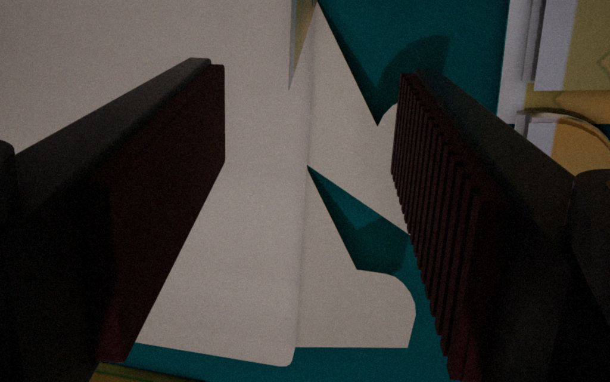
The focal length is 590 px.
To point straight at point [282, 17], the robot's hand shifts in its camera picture up.
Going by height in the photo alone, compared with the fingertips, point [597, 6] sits higher.
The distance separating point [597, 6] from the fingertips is 4 in.
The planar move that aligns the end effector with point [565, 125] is 3 in to the right and 1 in down.
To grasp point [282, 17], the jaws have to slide left.
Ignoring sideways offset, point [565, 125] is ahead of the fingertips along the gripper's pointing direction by 3 in.
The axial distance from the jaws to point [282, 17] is 4 in.
